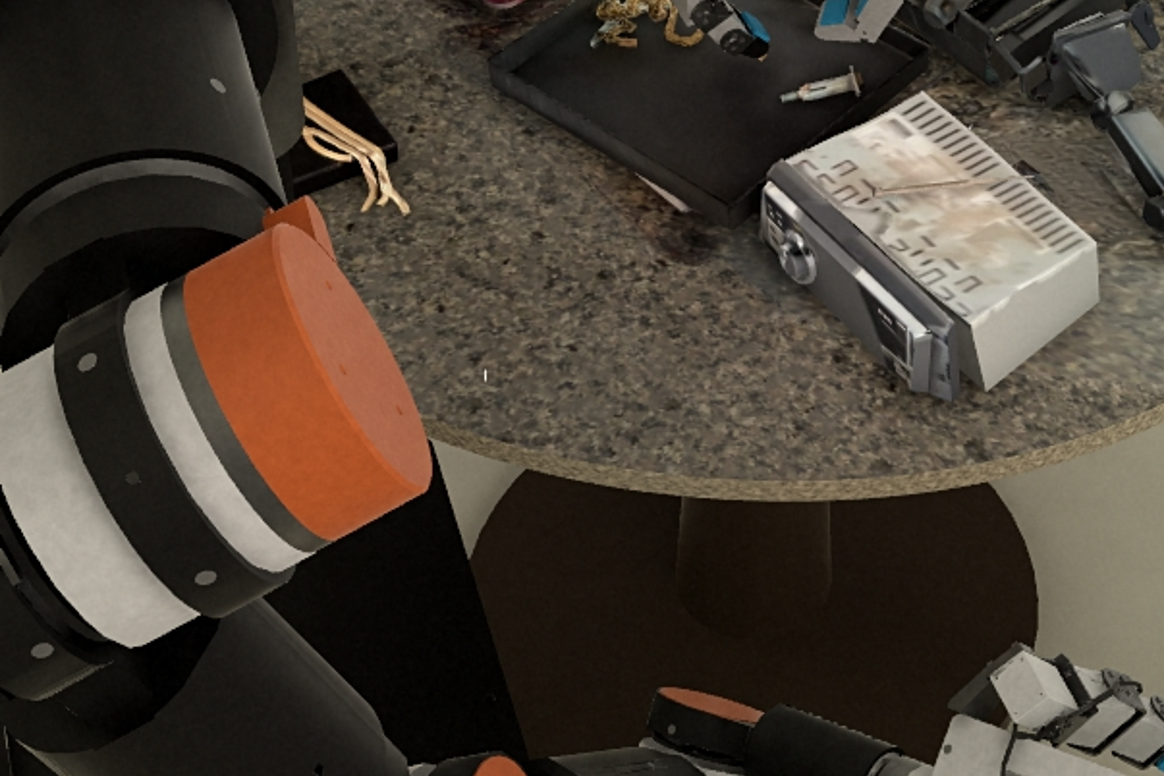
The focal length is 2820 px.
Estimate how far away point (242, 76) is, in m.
1.249
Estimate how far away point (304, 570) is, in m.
2.103
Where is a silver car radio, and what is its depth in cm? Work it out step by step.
Position in the image: (929, 261)
Endpoints: (822, 142), (1038, 350)
Apparent span = √((1038 - 822)² + (350 - 142)²) = 300 px
True span ≈ 20.4 cm
Depth = focal length · true span / apparent span = 2820 · 20.4 / 300 = 191.8 cm
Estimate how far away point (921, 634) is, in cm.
251.7
